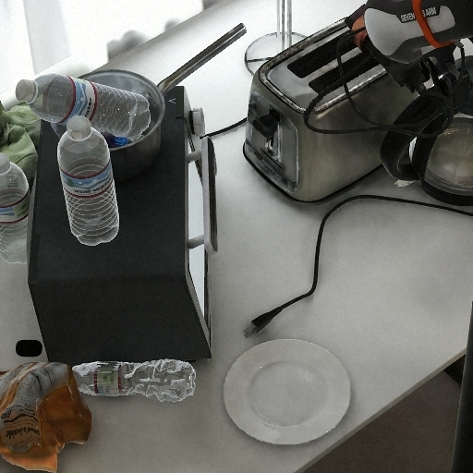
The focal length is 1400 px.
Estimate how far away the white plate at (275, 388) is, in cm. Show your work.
Actual size: about 17.0 cm
Edges: (223, 392), (350, 392)
Size in the image = 350 - 223 = 127 px
Distance = focal length * actual size / size in the image = 1400 * 17.0 / 127 = 187.4 cm
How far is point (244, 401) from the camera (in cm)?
187.1
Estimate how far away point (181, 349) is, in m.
1.883
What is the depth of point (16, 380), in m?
1.831
